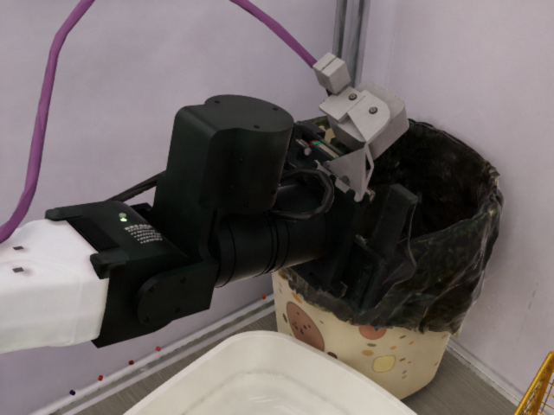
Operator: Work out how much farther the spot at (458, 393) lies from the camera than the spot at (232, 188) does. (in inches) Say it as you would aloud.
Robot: eighteen inches
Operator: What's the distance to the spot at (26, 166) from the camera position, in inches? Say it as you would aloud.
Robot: thirty inches
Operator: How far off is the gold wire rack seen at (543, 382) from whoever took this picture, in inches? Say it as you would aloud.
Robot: twenty-six inches
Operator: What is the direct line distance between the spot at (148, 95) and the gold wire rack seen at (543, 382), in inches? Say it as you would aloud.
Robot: nineteen inches
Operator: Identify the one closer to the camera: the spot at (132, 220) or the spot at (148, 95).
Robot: the spot at (132, 220)
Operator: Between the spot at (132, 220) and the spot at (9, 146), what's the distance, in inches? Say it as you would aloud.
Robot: thirteen inches
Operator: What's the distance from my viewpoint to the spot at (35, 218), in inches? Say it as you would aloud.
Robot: thirty-one inches
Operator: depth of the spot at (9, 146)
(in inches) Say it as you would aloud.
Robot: twenty-nine inches
